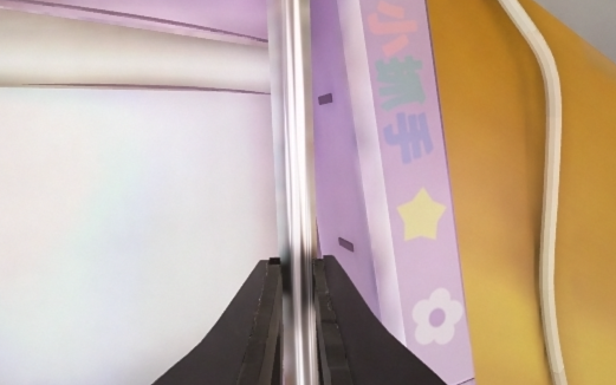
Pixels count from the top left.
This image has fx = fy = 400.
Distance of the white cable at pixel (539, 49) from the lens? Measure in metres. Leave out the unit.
0.217

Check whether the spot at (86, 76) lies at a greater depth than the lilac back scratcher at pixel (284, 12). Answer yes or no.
Yes

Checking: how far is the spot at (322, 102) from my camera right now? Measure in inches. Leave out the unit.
6.2

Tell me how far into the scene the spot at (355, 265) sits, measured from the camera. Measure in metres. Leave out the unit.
0.165

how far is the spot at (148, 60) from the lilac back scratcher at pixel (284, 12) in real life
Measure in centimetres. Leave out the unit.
9.8

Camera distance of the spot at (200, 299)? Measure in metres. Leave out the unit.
0.181

